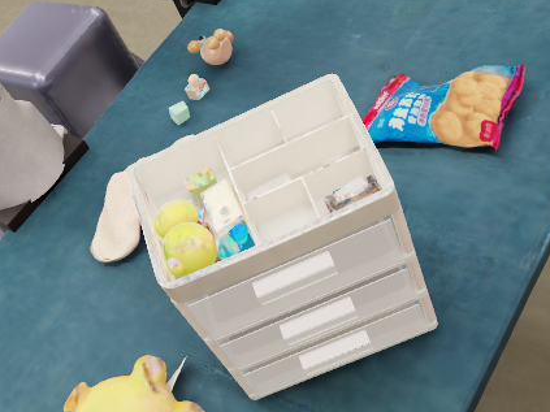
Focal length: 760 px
> Which has the larger distance to the camera, the yellow round toy at (x=189, y=235) or the yellow plush toy at (x=143, y=408)? Answer in JSON.
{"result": "yellow plush toy"}
> Identify whichever of the spot at (x=529, y=99) and the cream-white rectangular block at (x=221, y=211) lies farther from the camera. Answer in JSON.
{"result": "spot at (x=529, y=99)"}
> Guess how far the spot at (x=243, y=177) is from the lens. Report lengths in centimeters. A rough figure will do. Answer in JSON.
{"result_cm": 67}
> What's the range from the camera to the spot at (x=477, y=257)? Report lengths in centimeters. A rough figure will do. Answer in JSON.
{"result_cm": 81}
> From where this photo was taken, how far away is the spot at (x=323, y=406)? Report lengths in centimeters. A rough figure will do. Answer in JSON.
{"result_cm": 76}
